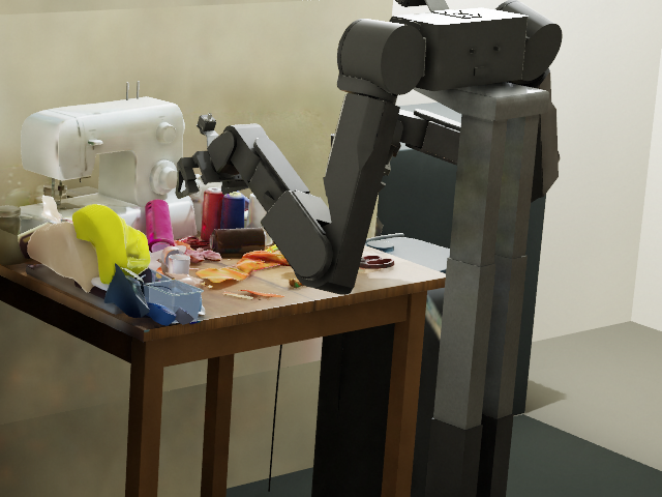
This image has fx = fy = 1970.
Q: What's the distance from my viewpoint to the yellow fabric at column 128, row 250 (metres)? Reply in plain English.
A: The yellow fabric at column 128, row 250 has a depth from the camera of 3.64 metres.
Q: Estimate the camera's range to the orange patterned fabric at column 252, row 258. (in metres) Reply in plain English.
A: Seen from the camera, the orange patterned fabric at column 252, row 258 lies at a depth of 4.01 metres.
Q: From where this photo was taken, how far away is the brown thread spool at column 251, row 235 (metres)? Reply in plain English.
A: The brown thread spool at column 251, row 235 is at a depth of 4.07 metres.
Q: between pixel column 223, row 85 and the beige crumpled sheet at column 70, row 259 which is further from camera
Reply in plain English.
A: As for pixel column 223, row 85 and the beige crumpled sheet at column 70, row 259, the farther away is pixel column 223, row 85.
